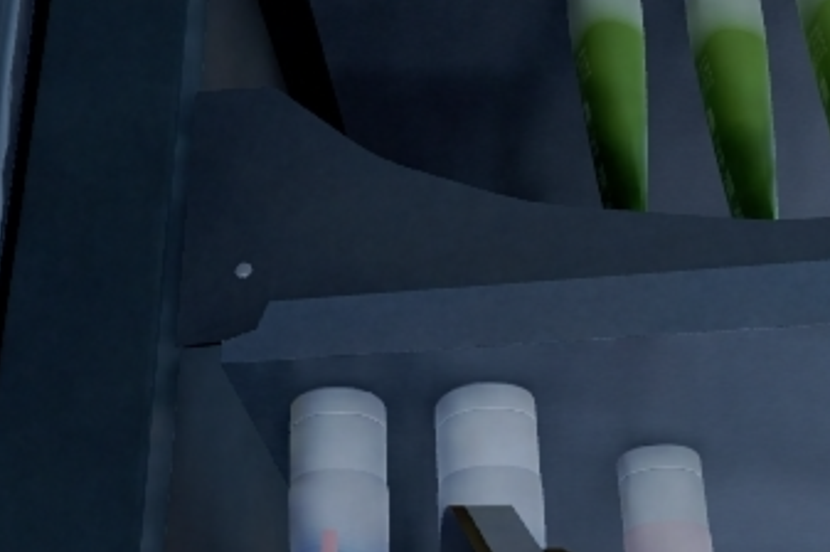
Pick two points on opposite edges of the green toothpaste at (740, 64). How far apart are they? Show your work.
Real size ≈ 3.0 cm
Opposite edges: (697, 71), (768, 61)
Size in pixels = √((768 − 697)² + (71 − 61)²) = 72 px
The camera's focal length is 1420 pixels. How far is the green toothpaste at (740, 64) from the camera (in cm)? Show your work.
Depth = focal length × real size / size in pixels = 1420 × 3.0 / 72 = 59.2 cm
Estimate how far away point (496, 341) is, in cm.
45.5
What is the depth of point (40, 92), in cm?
51.7
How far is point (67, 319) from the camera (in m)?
0.47
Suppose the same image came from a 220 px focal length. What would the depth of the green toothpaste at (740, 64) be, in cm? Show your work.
Depth = focal length × real size / size in pixels = 220 × 3.0 / 72 = 9.2 cm
